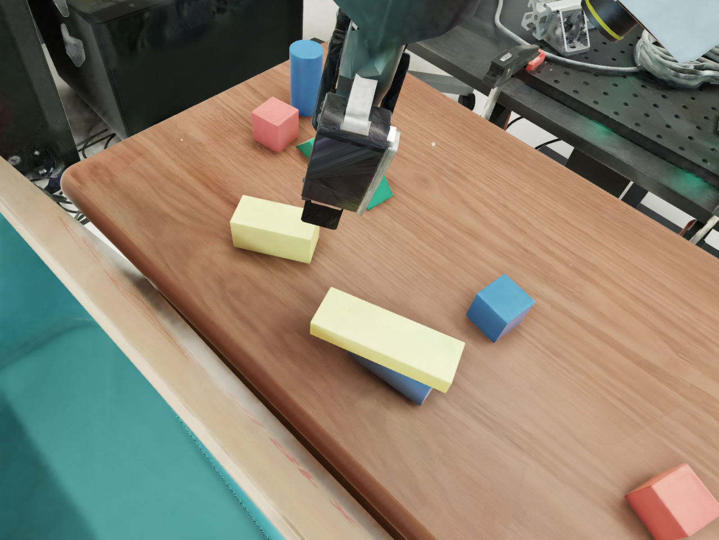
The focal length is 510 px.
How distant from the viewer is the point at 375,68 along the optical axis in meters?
0.195

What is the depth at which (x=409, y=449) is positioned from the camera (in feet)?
1.013

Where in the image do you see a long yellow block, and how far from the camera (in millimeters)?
[415, 351], 298 millimeters

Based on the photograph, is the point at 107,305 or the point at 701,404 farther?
the point at 701,404

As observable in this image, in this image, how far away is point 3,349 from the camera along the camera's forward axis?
44.8 centimetres

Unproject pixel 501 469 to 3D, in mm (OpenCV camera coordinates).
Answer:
(86, 121, 307)

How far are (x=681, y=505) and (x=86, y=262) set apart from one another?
34.7 centimetres

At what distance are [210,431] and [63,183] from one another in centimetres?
34.1

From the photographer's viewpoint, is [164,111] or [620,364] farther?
[164,111]

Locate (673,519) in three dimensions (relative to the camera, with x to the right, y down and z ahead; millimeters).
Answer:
(170, 134, 273)

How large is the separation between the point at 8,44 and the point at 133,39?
255mm

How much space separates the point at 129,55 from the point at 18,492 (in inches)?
43.46

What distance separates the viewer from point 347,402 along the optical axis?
322 millimetres

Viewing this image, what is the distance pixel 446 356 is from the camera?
29.8 centimetres

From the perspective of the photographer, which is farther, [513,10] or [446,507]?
[513,10]

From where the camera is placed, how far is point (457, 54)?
0.619 metres

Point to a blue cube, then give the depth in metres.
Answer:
(494, 316), 0.341 metres

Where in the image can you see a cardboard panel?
(89, 269)

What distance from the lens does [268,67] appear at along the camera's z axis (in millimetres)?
1574

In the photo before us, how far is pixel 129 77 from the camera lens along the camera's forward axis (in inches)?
49.05

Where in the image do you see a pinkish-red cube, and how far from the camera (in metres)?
(282, 122), 0.428 metres
